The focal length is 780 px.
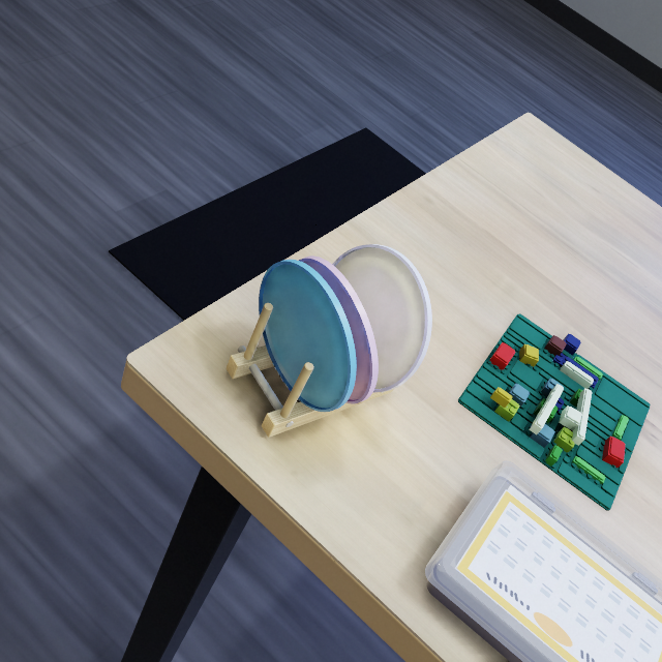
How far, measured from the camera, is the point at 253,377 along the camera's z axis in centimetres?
63.7

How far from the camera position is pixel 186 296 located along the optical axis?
1886mm

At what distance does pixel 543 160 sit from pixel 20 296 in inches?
47.48

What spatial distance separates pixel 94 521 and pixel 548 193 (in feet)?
3.310

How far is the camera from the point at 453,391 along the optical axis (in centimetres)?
70.3

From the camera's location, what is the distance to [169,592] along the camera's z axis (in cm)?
86.6

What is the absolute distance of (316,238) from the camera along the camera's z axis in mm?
2190

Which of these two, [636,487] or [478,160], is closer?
[636,487]

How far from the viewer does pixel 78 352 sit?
1.686m

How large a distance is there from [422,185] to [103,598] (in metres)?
0.941

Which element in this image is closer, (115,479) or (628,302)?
(628,302)

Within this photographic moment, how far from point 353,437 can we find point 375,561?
0.106m

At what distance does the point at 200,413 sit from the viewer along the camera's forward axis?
0.596 m

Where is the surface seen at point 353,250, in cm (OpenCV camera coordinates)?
(1.8, -6.5, 62.8)

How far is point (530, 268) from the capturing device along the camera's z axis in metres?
0.867

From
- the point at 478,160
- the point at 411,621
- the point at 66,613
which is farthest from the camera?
the point at 66,613

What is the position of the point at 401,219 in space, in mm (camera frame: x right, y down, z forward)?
(77, -121, 846)
